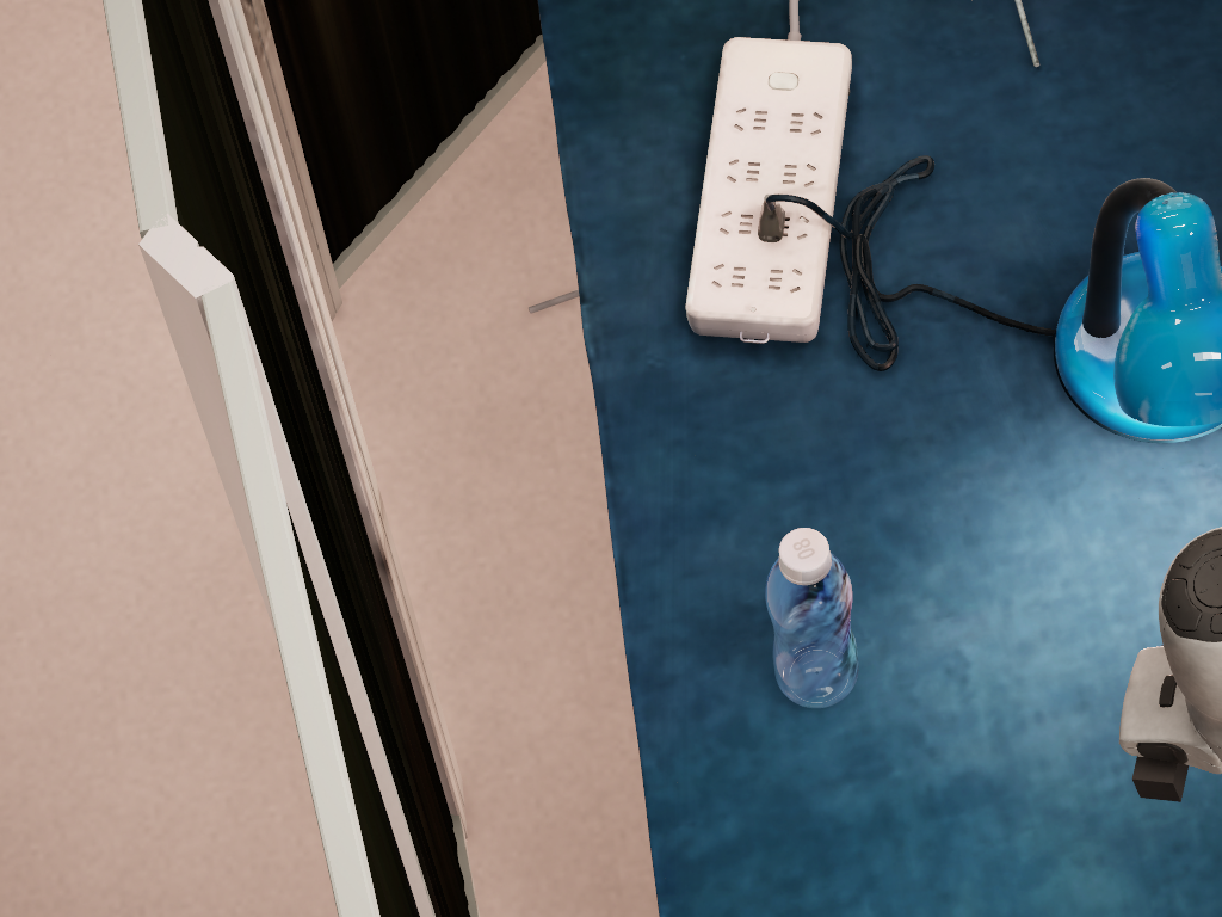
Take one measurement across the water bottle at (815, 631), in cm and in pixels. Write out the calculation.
Actual size ≈ 4.8 cm
Endpoints: (774, 635), (850, 628)
Size in pixels = √((850 - 774)² + (635 - 628)²) = 76 px
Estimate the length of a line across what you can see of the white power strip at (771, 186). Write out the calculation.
Actual size ≈ 9.0 cm
Endpoints: (704, 178), (835, 195)
Size in pixels = √((835 - 704)² + (195 - 178)²) = 132 px
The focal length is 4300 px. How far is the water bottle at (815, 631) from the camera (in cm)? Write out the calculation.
Distance = focal length × actual size / size in pixels = 4300 × 4.8 / 76 = 271.6 cm
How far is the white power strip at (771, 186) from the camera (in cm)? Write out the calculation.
Distance = focal length × actual size / size in pixels = 4300 × 9.0 / 132 = 293.2 cm
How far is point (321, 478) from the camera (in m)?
2.617
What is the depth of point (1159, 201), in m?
2.610
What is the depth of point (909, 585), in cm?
279.8
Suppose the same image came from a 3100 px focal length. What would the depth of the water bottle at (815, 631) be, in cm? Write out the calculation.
Distance = focal length × actual size / size in pixels = 3100 × 4.8 / 76 = 195.8 cm
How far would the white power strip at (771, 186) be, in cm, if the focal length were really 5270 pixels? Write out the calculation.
Distance = focal length × actual size / size in pixels = 5270 × 9.0 / 132 = 359.3 cm
